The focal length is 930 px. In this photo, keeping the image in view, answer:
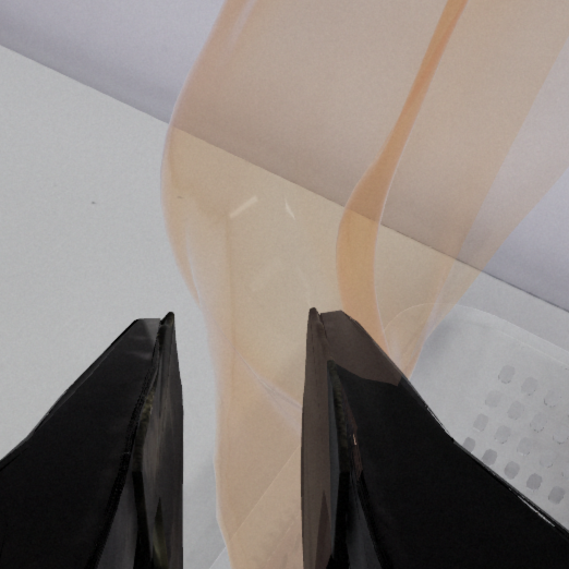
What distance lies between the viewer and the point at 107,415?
0.069m

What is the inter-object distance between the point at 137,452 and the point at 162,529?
0.019 meters

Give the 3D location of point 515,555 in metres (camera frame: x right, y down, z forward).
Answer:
(0.012, 0.015, 0.051)

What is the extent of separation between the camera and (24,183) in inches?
24.10

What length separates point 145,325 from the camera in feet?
0.305

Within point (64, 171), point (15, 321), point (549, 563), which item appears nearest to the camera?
point (549, 563)

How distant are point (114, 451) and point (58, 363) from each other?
438 mm

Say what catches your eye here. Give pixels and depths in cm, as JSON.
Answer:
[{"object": "white plastic basket", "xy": [454, 354], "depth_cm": 43.7}]

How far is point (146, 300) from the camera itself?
0.550 meters

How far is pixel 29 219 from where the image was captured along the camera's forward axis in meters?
0.582

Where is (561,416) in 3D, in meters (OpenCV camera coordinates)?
(0.126, 0.060, 0.431)

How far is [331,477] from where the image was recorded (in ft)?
0.236

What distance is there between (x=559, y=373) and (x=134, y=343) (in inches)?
14.53

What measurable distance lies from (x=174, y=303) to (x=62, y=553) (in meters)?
0.508

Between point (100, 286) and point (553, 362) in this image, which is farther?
point (100, 286)

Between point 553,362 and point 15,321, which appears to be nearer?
point 553,362

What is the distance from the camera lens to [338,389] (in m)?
0.073

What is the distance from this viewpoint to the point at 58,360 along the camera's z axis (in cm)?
48.9
